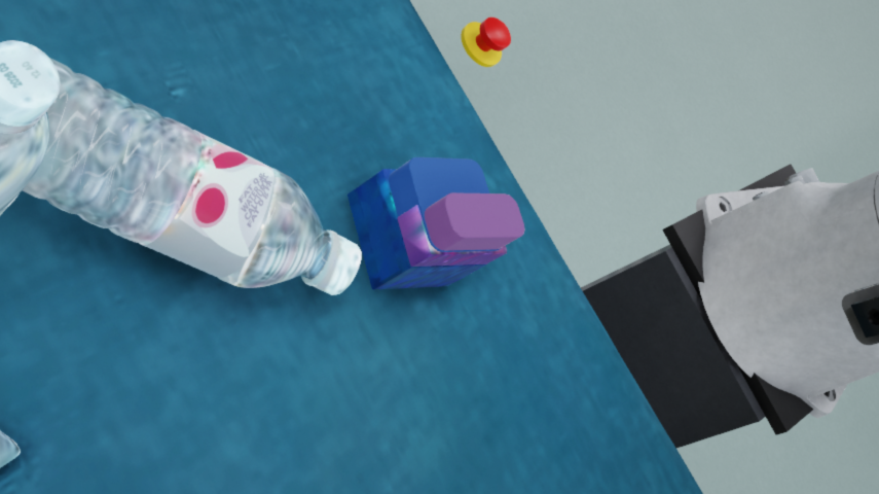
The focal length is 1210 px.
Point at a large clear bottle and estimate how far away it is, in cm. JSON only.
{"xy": [231, 224], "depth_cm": 60.9}
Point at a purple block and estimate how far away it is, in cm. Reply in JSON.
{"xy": [469, 215], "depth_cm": 68.4}
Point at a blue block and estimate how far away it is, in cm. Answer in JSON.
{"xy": [385, 198], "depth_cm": 71.6}
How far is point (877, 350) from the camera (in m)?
0.855
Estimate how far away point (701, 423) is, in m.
0.921
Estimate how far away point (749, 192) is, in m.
0.983
